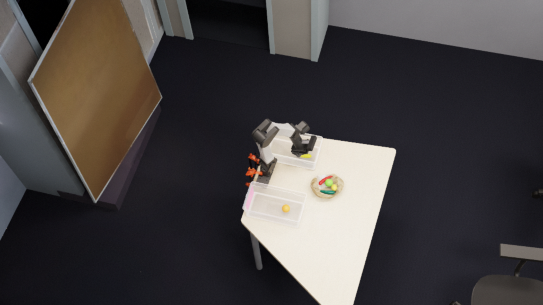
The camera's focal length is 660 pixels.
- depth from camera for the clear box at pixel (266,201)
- 3.68 m
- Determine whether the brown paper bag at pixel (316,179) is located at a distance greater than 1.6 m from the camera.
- yes
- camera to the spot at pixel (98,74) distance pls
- 3.97 m
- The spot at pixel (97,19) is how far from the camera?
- 3.81 m
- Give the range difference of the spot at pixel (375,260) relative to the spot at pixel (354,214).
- 0.63 m
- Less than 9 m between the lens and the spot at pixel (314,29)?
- yes
